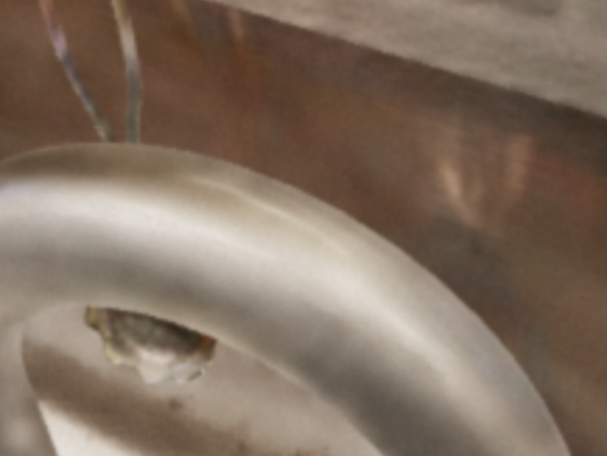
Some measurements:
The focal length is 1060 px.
### I need the actual distance from the surface at (426, 247) to the surface at (12, 281), not the on-screen one. Roughly is fine.
Close to 18cm.

### which one is more distant the surface at (426, 247) or the surface at (12, 281)
The surface at (426, 247), it's more distant.

### Which is the far one, the surface at (197, 138) or the surface at (71, 163)?
The surface at (197, 138) is further away.

### For this image, determine the depth of the surface at (488, 398). Roughly is fine.
It's 11cm away.

